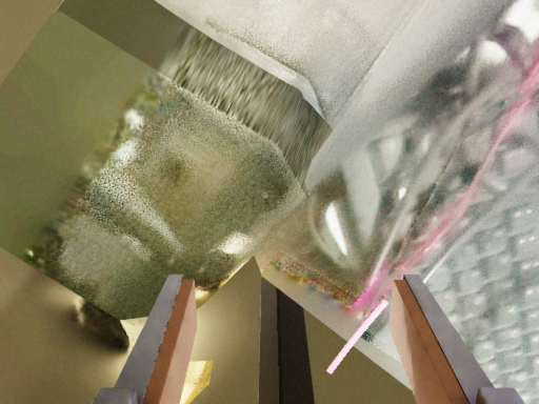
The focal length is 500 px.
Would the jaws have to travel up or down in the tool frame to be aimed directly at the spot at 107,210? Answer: down
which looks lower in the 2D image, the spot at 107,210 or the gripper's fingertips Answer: the gripper's fingertips
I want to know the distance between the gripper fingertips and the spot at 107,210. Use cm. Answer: approx. 22.0 centimetres
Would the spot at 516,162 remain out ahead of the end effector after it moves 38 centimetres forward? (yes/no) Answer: no
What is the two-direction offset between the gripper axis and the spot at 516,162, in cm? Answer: right 14.2 centimetres / down 1.3 centimetres
